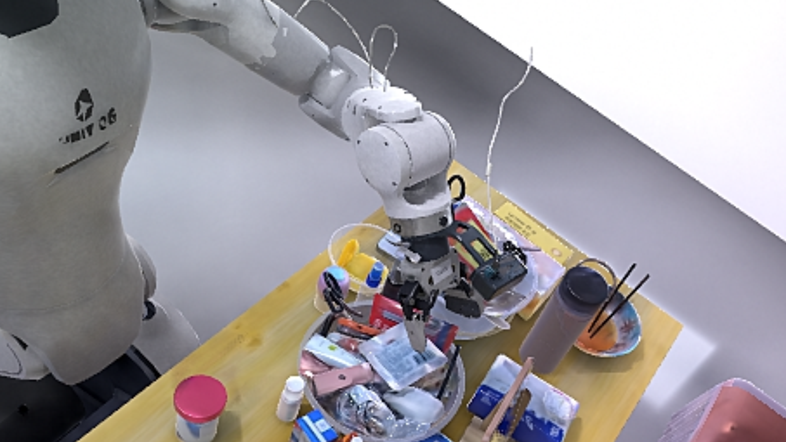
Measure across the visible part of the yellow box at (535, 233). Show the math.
Real size: about 16.3 cm
Edge pixels: (499, 207), (568, 258)
Size in the image = sqrt((568 - 499)^2 + (258 - 207)^2) = 86 px
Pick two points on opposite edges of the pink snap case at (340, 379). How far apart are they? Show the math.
Real size: about 8.7 cm
Edge pixels: (312, 387), (372, 371)
Size in the image = sqrt((372 - 312)^2 + (387 - 371)^2) = 62 px
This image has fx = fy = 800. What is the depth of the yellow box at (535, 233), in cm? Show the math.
Depth = focal length * real size / size in the image = 800 * 16.3 / 86 = 151.6 cm
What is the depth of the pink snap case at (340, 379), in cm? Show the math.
Depth = focal length * real size / size in the image = 800 * 8.7 / 62 = 112.3 cm
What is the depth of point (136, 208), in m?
2.10
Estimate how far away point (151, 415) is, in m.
1.10
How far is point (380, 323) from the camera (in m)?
1.25
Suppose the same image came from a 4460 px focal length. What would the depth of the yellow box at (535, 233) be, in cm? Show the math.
Depth = focal length * real size / size in the image = 4460 * 16.3 / 86 = 845.3 cm
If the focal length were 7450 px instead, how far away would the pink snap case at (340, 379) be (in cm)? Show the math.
Depth = focal length * real size / size in the image = 7450 * 8.7 / 62 = 1045.4 cm
